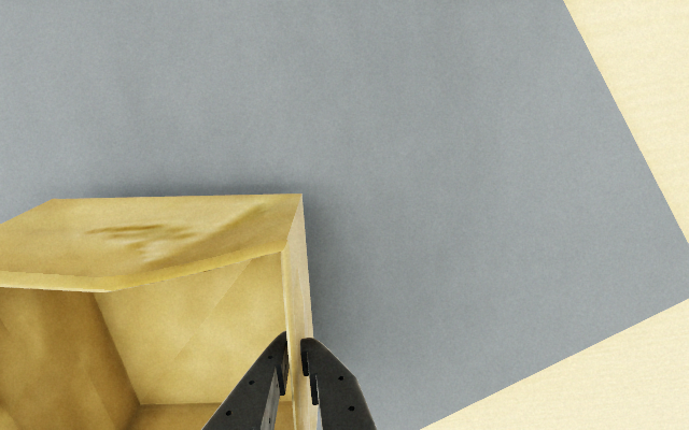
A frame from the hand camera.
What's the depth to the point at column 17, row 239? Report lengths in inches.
About 4.2 inches.
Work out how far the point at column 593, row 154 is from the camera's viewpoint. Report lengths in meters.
About 0.144 meters.
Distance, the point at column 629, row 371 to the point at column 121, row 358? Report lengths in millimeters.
About 305 millimeters.
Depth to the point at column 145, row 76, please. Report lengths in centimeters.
About 12.9 centimeters.
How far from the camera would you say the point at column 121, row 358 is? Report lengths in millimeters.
About 172 millimeters.
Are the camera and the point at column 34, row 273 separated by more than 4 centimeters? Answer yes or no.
Yes.
